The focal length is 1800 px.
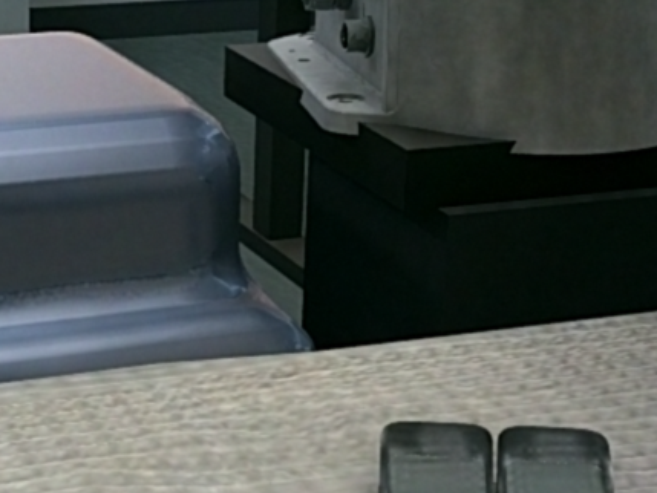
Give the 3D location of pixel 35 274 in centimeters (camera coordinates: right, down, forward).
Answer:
(-11.5, 1.1, 70.5)

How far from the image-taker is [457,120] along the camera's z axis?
739mm

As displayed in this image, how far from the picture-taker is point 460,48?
735mm

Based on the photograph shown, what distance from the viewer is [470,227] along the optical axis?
0.72 metres

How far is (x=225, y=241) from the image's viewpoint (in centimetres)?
74.5

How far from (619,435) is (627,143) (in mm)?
257

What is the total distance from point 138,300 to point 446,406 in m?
0.23

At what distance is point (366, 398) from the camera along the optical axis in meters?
0.52

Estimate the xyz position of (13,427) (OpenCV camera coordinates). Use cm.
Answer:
(-8.7, 5.0, 49.1)

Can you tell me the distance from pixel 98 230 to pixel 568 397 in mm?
248

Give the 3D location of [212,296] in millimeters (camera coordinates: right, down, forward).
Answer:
(-48, 20, 737)

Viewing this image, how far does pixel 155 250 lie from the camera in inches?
28.54

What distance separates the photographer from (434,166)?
0.72 meters

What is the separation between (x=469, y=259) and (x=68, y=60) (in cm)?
21.4

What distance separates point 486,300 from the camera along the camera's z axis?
738 millimetres

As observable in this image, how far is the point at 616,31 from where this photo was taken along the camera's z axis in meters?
0.73
